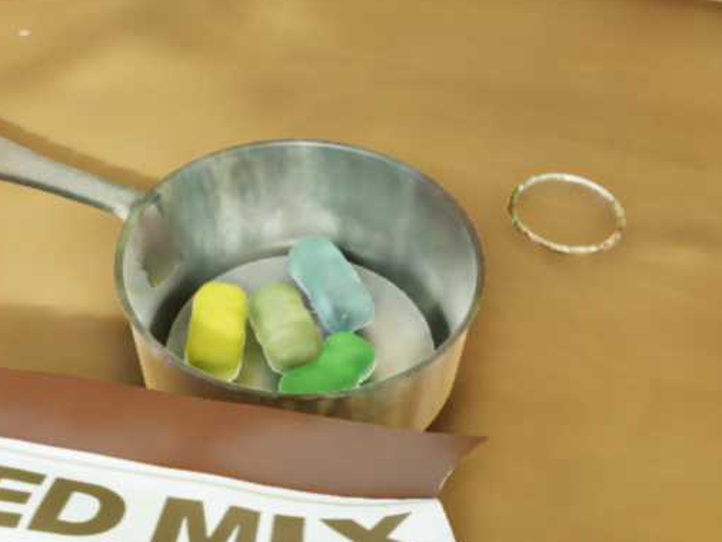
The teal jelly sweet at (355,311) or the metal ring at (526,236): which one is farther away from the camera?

The metal ring

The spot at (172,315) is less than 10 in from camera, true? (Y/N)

Y

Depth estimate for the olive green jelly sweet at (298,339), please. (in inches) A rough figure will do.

7 in

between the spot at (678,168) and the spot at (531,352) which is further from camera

The spot at (678,168)

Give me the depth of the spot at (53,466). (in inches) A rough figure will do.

5 in

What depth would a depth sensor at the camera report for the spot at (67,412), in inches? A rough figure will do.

5 in

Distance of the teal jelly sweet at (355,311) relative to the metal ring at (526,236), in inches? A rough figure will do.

2 in

